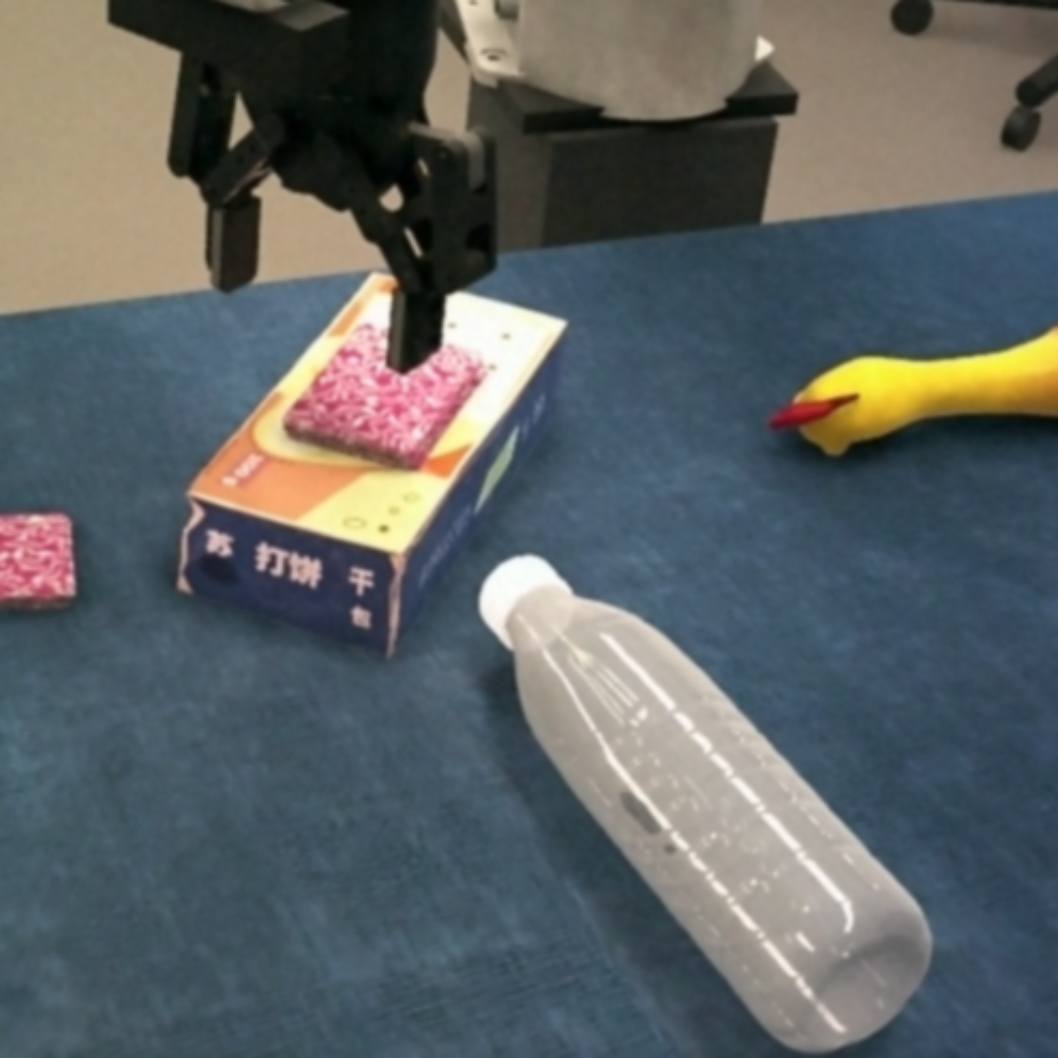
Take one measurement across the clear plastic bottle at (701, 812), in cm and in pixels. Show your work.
True size ≈ 6.2 cm
Endpoints: (638, 871), (772, 747)
Size in the image = √((772 − 638)² + (871 − 747)²) = 183 px
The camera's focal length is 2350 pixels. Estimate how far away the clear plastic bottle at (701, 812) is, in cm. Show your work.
Distance from the camera = focal length × true size ÷ size in the image = 2350 × 6.2 ÷ 183 = 79.6 cm
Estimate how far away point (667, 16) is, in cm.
131.6
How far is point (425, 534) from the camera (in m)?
0.919
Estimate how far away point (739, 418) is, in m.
1.090
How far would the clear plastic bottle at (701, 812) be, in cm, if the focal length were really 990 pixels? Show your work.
Distance from the camera = focal length × true size ÷ size in the image = 990 × 6.2 ÷ 183 = 33.5 cm
